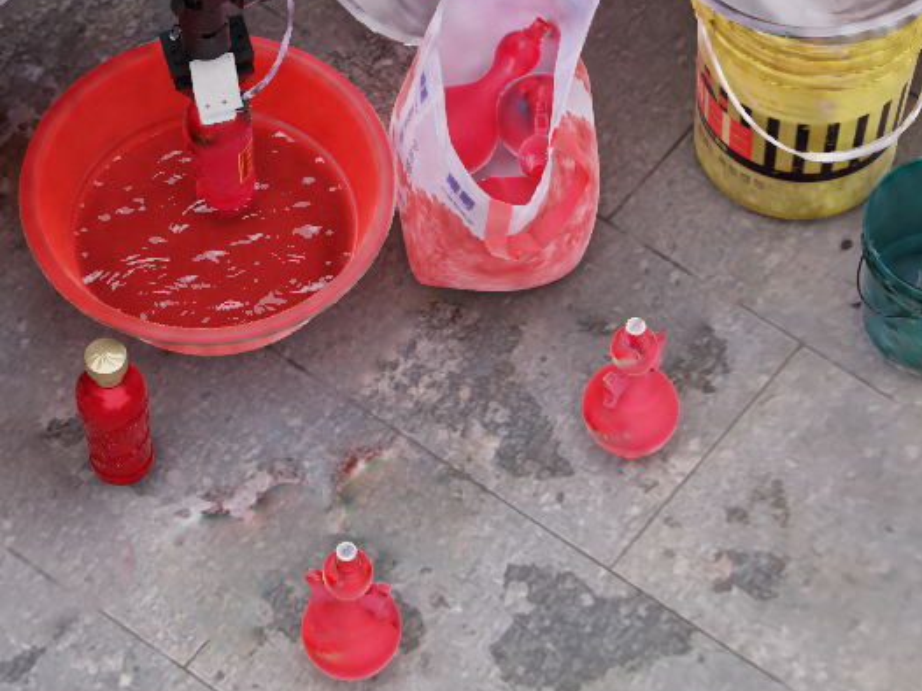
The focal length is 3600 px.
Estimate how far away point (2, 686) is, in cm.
414.5
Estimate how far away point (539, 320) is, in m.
4.457
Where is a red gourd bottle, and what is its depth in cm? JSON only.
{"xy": [346, 628], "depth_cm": 408.1}
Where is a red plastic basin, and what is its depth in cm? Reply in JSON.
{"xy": [239, 290], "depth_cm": 440.5}
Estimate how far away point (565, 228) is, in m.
4.411
